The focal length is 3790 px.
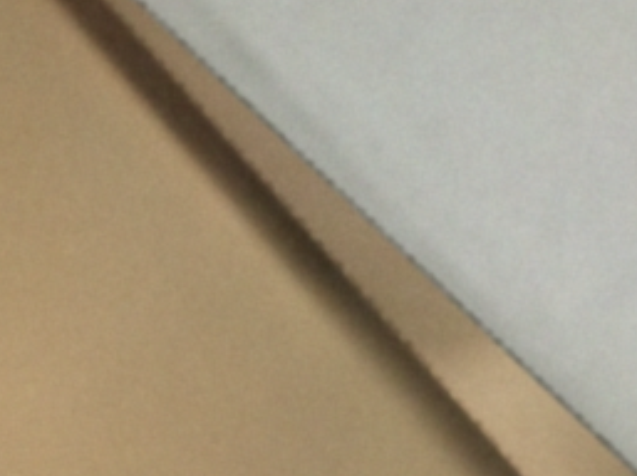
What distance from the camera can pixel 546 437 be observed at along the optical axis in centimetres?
34.5

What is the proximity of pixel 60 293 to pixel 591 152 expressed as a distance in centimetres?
5.5

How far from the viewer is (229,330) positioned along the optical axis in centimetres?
35.7

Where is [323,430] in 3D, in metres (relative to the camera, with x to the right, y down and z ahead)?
(0.000, 0.018, 0.347)

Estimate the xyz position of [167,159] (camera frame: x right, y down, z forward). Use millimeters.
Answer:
(-15, -8, 373)

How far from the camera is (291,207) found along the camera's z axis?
0.370m

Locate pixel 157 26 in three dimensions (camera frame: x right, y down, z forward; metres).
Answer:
(-0.017, -0.022, 0.389)

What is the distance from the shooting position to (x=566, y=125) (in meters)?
0.381

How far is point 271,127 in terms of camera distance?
1.281 feet

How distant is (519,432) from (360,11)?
0.223ft

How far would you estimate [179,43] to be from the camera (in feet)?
1.316

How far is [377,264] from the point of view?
36.2cm

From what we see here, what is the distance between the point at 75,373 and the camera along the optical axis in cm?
35.8

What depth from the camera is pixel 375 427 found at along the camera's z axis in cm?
34.6
